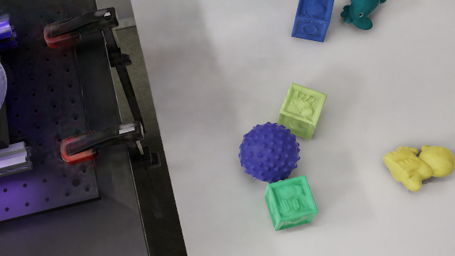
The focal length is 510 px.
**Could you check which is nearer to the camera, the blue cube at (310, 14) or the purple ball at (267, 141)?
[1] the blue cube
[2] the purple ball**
[2]

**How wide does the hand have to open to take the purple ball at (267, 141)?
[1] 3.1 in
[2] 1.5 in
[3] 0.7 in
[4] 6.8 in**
[1]

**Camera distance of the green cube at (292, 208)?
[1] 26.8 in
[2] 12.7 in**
[1]

